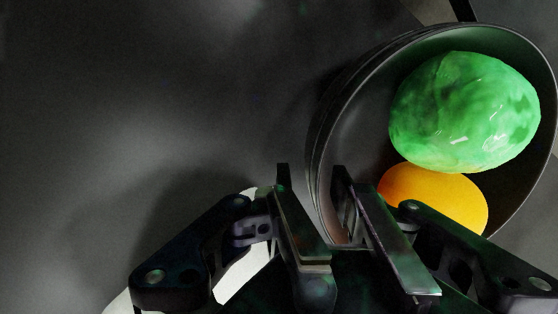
If I'm looking through this camera, how far away is the green ball at [453, 102]? Report lengths in centimetres. Reply in plain English.

15.2 cm.

Please compare the black bowl at [325, 107] and the surface at [500, 1] and say which is nearer to the camera. Reply in plain English.

The black bowl at [325, 107] is closer to the camera.

distance from the surface at [195, 50] to the surface at [500, 1]? Report lengths in centimetres. Reply in plain English.

Estimated: 22.8 cm.

